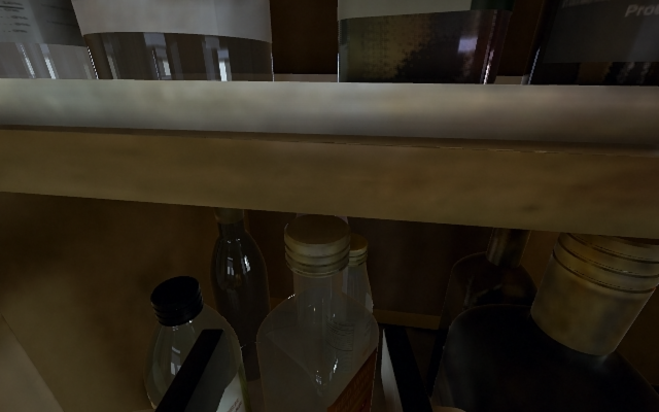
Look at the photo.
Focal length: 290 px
[INFO] the surface at (264, 410) side-to-side offset from the gripper axis (m): left: 0.060
[INFO] jaws-to-surface at (506, 71) translation (m): right: 0.182, up: 0.124, forward: 0.221
[INFO] remaining TCP advance to the surface at (274, 251) (m): 0.292
[INFO] the surface at (264, 410) forward distance from tips along the tool axis (m): 0.140
[INFO] the surface at (274, 251) lateral offset from the gripper axis (m): left: 0.071
[INFO] hand-cam up/down offset from the gripper's centerline to the surface at (264, 410) (m): down: 0.212
